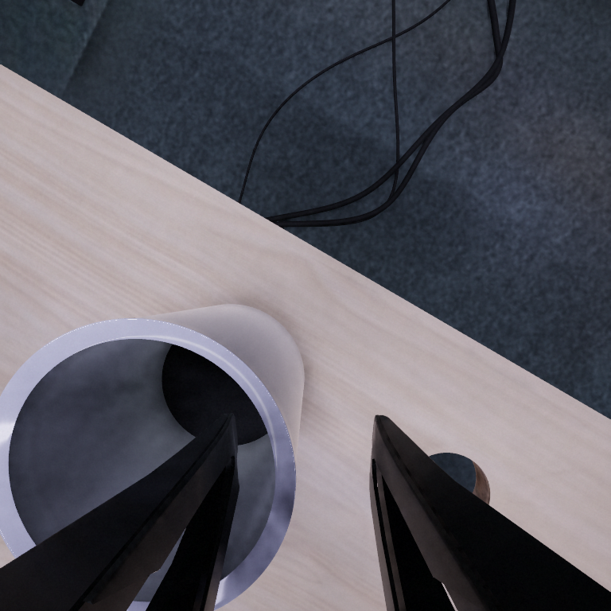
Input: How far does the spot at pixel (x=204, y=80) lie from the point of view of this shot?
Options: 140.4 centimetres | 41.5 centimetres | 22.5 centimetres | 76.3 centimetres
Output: 76.3 centimetres
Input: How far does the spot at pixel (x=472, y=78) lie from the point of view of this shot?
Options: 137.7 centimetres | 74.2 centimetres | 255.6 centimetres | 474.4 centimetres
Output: 74.2 centimetres
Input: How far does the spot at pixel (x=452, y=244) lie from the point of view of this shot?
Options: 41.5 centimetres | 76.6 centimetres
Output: 76.6 centimetres
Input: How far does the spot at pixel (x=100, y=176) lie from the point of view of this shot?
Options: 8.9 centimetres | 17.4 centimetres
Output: 17.4 centimetres
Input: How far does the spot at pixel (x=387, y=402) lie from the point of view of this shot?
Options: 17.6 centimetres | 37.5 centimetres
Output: 17.6 centimetres
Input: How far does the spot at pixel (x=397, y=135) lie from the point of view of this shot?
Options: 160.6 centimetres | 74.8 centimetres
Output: 74.8 centimetres
